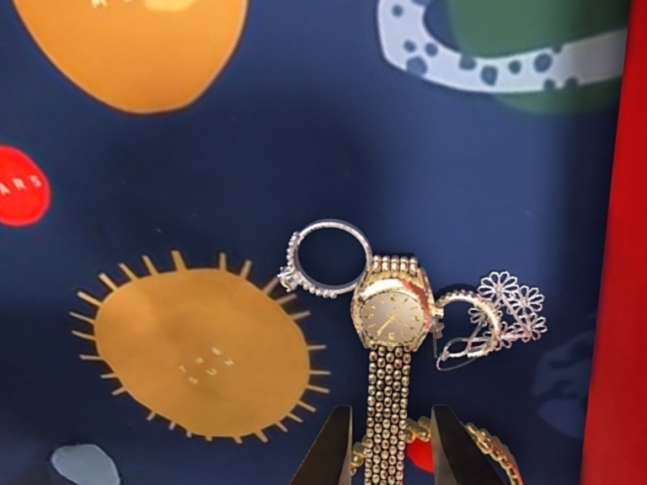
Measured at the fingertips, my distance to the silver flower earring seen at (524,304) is 1.8 inches.
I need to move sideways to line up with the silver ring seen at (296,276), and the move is 0.9 inches left.
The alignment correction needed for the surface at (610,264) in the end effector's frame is 2.0 inches right and 1.7 inches up.
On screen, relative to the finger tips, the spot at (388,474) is lower.
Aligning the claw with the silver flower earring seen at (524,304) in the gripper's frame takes 1.3 inches right and 1.2 inches up.
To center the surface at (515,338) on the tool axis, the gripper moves 1.3 inches right and 0.8 inches up.
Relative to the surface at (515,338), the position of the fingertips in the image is lower.
